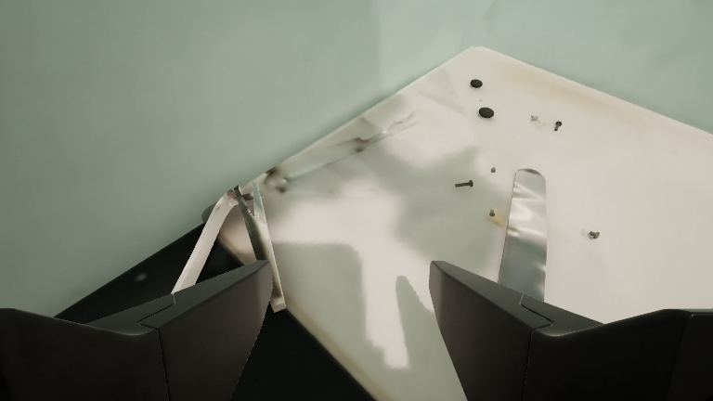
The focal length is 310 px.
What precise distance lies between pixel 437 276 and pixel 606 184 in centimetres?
16.6

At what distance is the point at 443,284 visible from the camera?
3.44 inches

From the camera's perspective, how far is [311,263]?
14.7cm

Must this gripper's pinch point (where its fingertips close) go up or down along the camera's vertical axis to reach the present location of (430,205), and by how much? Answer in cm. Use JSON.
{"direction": "up", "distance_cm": 2.3}

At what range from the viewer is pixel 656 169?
202mm

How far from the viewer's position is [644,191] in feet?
0.618

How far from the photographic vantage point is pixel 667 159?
20.9 centimetres

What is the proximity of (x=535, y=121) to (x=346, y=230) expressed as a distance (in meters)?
0.170

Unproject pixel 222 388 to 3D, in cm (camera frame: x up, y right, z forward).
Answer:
(-4.3, -3.1, 7.2)

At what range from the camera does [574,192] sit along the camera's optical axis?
0.185m

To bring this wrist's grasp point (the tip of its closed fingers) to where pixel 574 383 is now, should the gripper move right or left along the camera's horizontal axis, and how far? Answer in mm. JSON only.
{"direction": "right", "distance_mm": 32}

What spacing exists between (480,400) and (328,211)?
11.4cm

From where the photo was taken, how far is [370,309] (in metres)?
0.135

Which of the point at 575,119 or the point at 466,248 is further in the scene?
the point at 575,119

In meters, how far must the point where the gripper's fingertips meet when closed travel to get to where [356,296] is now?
0.038

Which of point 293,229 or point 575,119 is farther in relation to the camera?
point 575,119

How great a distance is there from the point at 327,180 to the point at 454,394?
11.9 centimetres

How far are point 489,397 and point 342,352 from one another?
0.070m

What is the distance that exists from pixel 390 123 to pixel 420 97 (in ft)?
0.144

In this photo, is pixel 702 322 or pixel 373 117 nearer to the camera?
pixel 702 322

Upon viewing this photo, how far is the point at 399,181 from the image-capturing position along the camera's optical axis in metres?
0.184

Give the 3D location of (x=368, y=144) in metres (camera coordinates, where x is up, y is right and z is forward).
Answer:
(0.037, 0.008, 0.203)

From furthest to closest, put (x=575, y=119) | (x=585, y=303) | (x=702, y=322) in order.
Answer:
(x=575, y=119) > (x=585, y=303) > (x=702, y=322)

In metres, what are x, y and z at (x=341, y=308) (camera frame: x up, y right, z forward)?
(-0.047, -0.007, 0.134)

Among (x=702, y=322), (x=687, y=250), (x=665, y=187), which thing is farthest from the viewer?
(x=665, y=187)

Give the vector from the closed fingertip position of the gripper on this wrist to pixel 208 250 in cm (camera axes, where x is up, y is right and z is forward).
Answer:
(0.3, -6.6, 3.9)

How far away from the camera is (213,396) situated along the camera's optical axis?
0.068 metres
